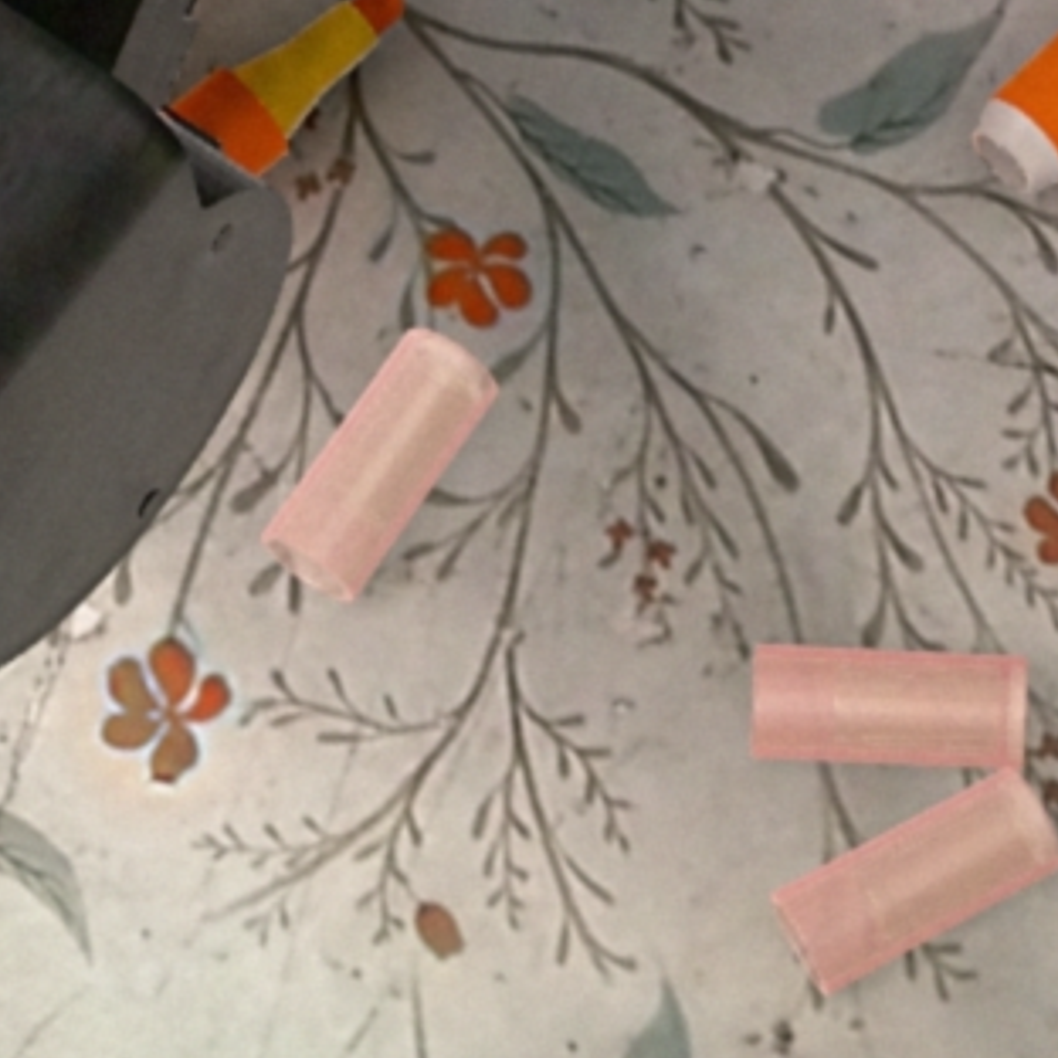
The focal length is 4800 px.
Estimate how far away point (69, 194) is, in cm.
42.8
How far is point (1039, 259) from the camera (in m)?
0.65
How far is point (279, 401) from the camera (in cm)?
65.2
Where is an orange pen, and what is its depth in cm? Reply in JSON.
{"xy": [262, 130], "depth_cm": 65.0}
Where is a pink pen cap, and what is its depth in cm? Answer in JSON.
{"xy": [317, 517], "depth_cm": 62.9}
